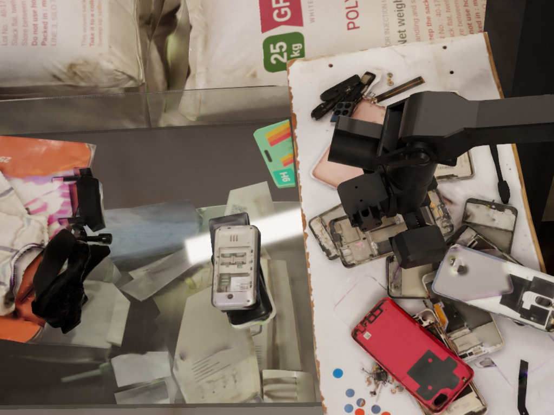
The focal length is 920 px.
<question>Find the distance between the small black brush at pixel <502, 184> and the camera. No need to be exact. Say it as you would aloud.</question>
<answer>one hundred thirty-two centimetres</answer>
<question>From the camera, how far is pixel <435, 340>? No need to be exact. Say it as you would aloud.</question>
<answer>one hundred twenty-two centimetres</answer>
<question>The red phone back cover at pixel <403, 350> and pixel <396, 146>: which is further from the camera?</question>
<answer>the red phone back cover at pixel <403, 350></answer>
<question>distance from the phone back panel at pixel <473, 279> to the black strip at pixel <523, 370>? No need to be exact. Say it as you would aloud.</question>
<answer>fourteen centimetres</answer>
<question>the depth at the phone back panel at pixel <473, 279>? No need to be exact. Say it as you would aloud.</question>
<answer>one hundred twenty-five centimetres</answer>
<question>Kindly provide the distance between the small black brush at pixel <502, 184> and the red phone back cover at pixel <403, 350>. No need to be exact. Say it as you would aloud.</question>
<answer>twenty-nine centimetres</answer>
<question>Which sits in front relative to the camera, pixel <527, 21> or the black strip at pixel <523, 370>?</question>
<answer>the black strip at pixel <523, 370></answer>
